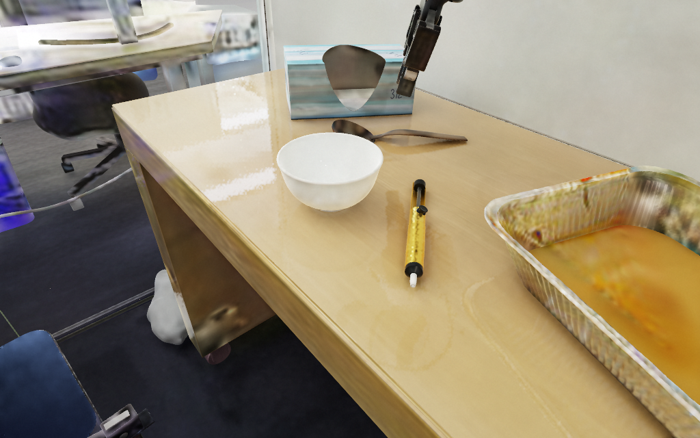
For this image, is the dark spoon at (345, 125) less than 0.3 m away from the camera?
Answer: No.
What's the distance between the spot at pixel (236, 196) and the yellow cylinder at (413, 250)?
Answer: 0.244 m.
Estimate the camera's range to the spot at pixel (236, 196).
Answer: 0.525 m.
